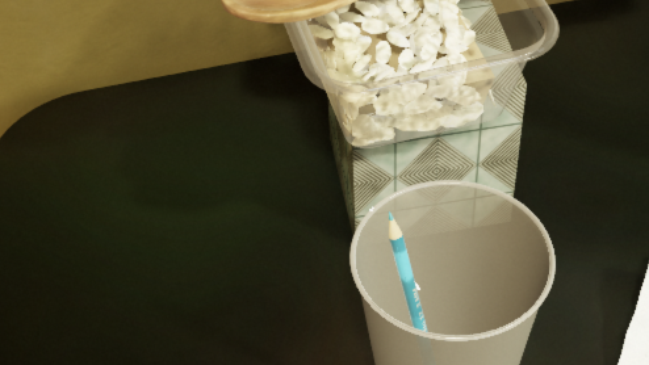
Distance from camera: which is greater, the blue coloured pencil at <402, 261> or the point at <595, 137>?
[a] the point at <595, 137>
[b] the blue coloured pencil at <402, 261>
a
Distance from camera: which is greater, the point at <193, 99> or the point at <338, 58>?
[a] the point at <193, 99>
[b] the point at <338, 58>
a
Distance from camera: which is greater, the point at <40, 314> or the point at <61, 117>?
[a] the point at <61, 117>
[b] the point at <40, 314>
a
